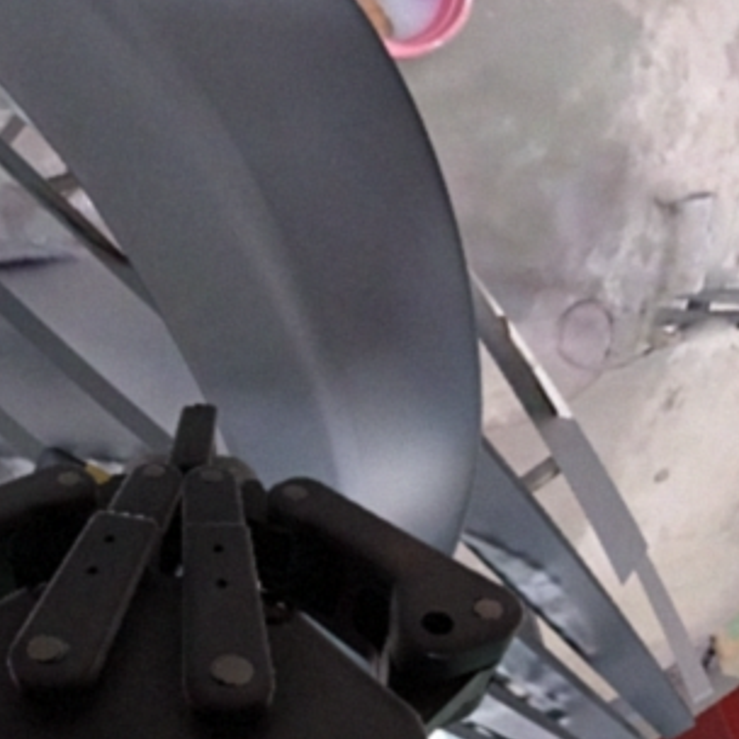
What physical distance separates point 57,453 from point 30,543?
0.724 ft

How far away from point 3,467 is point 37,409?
6.1 centimetres

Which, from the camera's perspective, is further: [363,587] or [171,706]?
[363,587]

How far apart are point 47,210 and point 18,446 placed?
0.16 meters

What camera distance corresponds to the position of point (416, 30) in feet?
2.99

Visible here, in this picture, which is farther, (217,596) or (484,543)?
(484,543)

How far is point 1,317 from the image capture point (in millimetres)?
257

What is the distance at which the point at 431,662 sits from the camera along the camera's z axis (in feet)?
0.27

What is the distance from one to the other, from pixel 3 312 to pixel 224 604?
26.0cm

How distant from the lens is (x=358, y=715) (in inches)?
2.79

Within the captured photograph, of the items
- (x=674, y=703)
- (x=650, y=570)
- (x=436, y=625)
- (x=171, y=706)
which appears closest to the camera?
(x=171, y=706)

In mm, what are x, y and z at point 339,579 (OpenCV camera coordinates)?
(-5, 46, 120)

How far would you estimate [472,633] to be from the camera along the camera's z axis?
8.5cm

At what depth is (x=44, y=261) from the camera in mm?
246

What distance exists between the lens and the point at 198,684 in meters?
0.06

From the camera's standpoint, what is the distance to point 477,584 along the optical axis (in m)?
0.10

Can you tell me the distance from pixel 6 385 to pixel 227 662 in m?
0.28

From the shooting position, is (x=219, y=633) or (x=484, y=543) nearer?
(x=219, y=633)

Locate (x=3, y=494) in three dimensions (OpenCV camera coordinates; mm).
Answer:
(-73, 27, 96)

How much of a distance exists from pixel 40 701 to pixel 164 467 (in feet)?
0.21

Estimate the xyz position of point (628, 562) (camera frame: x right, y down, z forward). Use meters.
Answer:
(0.233, 0.166, 0.448)

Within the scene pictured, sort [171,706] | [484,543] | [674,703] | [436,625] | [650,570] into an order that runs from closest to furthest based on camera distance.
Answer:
[171,706] → [436,625] → [484,543] → [674,703] → [650,570]

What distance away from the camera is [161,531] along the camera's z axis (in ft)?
0.33
